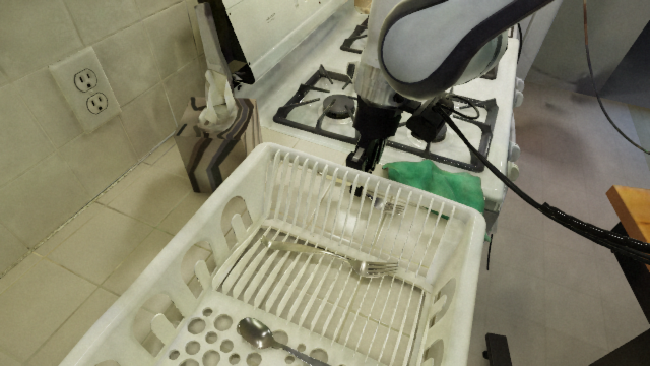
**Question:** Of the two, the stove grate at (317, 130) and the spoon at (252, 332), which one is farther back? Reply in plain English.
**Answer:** Between the spoon at (252, 332) and the stove grate at (317, 130), the one that lies farther from the camera is the stove grate.

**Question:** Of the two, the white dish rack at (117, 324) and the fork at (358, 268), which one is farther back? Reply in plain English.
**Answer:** Between the fork at (358, 268) and the white dish rack at (117, 324), the one that lies farther from the camera is the fork.

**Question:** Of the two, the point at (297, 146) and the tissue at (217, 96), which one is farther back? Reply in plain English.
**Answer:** Between the tissue at (217, 96) and the point at (297, 146), the one that lies farther from the camera is the point at (297, 146).

